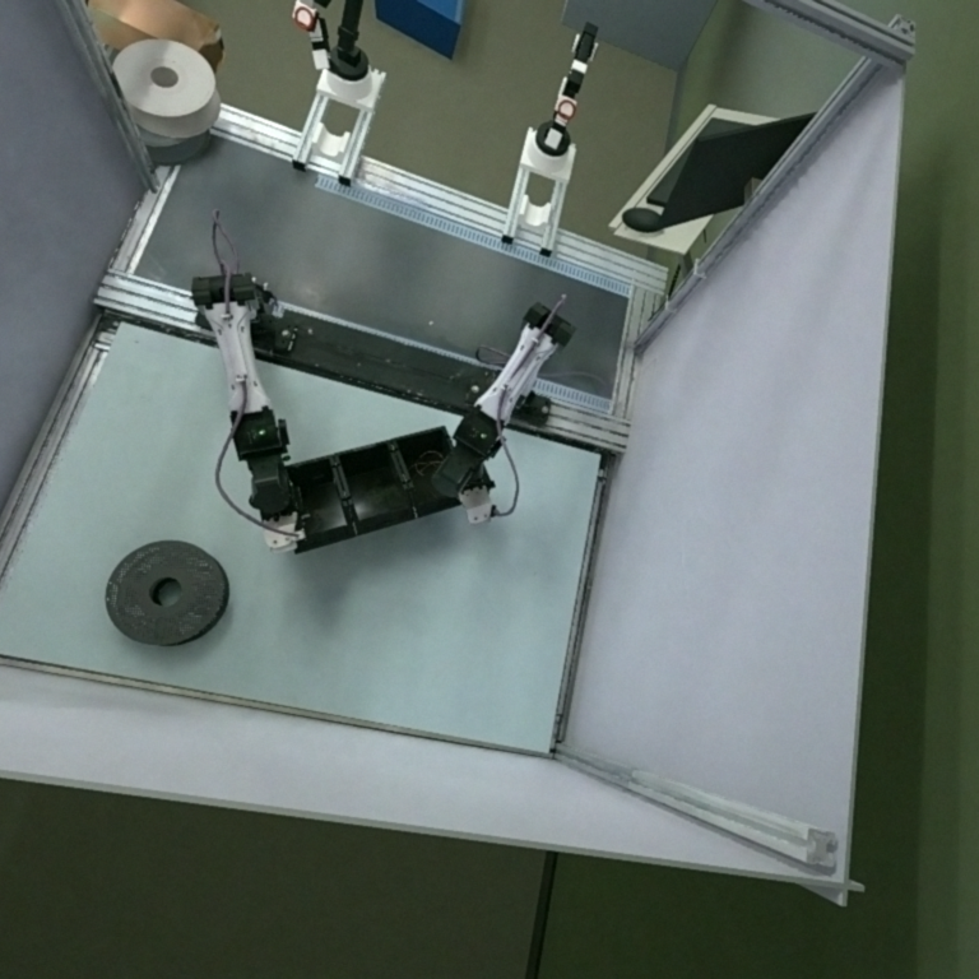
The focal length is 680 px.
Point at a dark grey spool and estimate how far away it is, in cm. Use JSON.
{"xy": [198, 597], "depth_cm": 132.5}
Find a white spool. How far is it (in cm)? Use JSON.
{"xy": [186, 97], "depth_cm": 149.8}
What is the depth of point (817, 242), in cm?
104.4
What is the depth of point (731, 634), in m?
0.966
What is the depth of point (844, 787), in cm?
66.8
